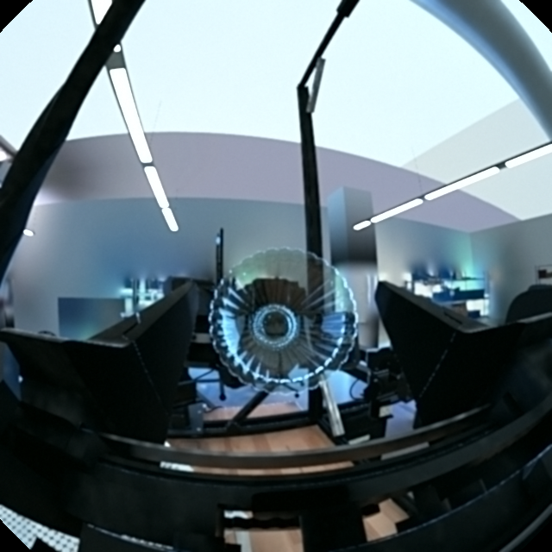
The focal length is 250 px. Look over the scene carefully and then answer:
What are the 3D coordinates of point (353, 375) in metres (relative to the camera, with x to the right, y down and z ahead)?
(0.231, 0.298, 0.696)

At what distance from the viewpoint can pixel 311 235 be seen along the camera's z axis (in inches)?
25.78

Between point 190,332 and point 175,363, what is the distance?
16mm

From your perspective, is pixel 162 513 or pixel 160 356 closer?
pixel 162 513

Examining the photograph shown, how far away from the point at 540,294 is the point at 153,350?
3.557 feet

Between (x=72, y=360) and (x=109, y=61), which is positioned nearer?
(x=72, y=360)

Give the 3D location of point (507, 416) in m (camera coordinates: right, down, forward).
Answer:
(0.059, 0.036, 0.038)

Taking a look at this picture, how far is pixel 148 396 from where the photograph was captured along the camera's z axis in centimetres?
6.1

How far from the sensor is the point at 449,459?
27mm

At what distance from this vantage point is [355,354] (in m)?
0.248

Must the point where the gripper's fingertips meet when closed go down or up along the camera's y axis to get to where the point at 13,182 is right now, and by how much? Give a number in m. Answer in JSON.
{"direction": "up", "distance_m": 0.018}

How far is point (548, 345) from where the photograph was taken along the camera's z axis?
4.0cm

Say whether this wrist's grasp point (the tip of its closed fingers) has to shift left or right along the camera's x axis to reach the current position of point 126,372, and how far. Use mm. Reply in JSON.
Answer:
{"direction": "left", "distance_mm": 43}

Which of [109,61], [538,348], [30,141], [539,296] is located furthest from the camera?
[109,61]

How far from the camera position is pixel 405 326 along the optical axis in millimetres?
87

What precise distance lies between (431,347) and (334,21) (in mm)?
798

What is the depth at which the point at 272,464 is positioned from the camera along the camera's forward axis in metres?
0.044

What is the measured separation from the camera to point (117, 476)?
32 mm

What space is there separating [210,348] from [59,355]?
238 millimetres

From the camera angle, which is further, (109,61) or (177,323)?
(109,61)

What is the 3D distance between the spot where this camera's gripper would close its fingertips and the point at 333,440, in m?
0.583

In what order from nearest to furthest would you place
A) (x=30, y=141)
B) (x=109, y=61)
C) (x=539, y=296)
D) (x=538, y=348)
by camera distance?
(x=30, y=141) < (x=538, y=348) < (x=539, y=296) < (x=109, y=61)

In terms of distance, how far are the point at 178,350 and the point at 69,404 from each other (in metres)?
0.049

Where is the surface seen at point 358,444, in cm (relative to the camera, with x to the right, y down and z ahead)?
(1.7, 3.6, 4.3)

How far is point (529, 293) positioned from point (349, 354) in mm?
902

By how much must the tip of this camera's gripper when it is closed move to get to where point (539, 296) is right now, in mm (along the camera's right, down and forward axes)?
(928, 64, 436)

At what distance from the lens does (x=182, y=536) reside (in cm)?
1.9
